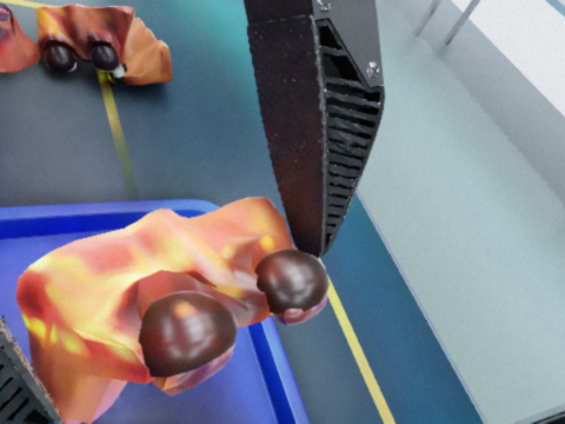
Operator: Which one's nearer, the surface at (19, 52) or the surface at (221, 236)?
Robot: the surface at (221, 236)
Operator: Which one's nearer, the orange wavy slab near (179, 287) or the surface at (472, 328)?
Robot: the orange wavy slab near (179, 287)
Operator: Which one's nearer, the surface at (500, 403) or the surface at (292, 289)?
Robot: the surface at (292, 289)
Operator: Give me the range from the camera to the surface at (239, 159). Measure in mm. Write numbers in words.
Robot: three hundred sixty-one millimetres
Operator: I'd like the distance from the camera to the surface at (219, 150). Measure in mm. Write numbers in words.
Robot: three hundred fifty-nine millimetres
